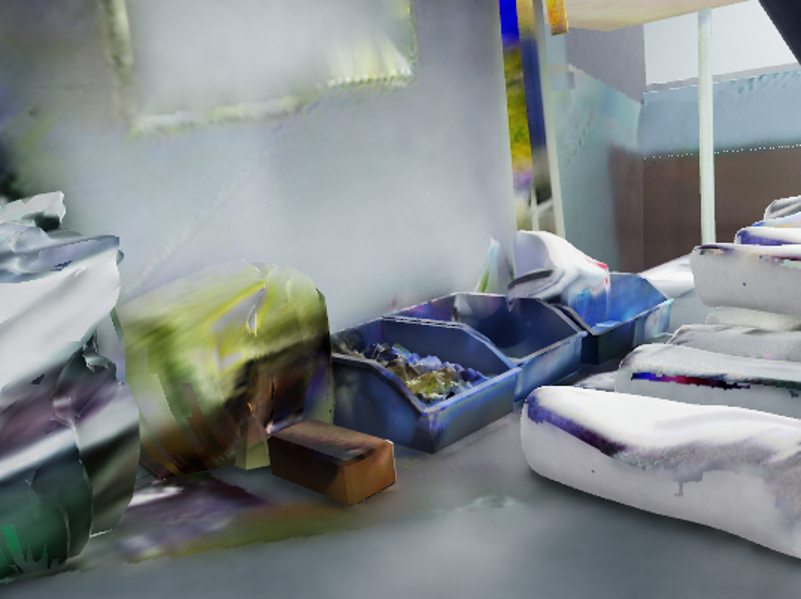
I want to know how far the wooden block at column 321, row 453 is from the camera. about 527 mm
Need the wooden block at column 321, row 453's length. about 110 mm
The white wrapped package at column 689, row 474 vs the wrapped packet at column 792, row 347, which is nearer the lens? the white wrapped package
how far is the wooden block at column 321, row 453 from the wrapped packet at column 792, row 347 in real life about 378 mm
